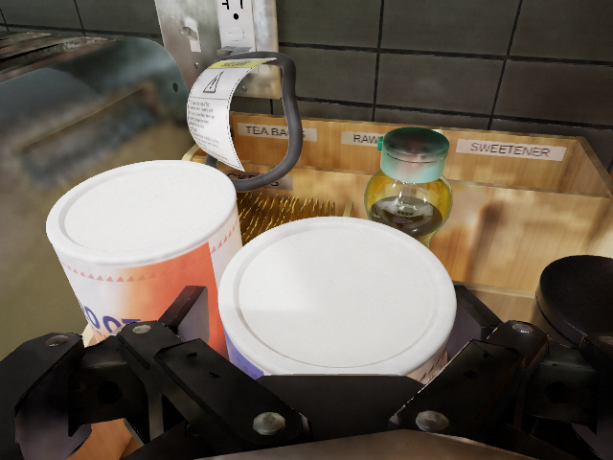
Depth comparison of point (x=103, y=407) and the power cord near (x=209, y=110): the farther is the power cord near (x=209, y=110).
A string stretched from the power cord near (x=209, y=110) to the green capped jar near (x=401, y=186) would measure 126 mm.
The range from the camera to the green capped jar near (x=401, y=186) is 245 mm.
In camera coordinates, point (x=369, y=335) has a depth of 128 mm.
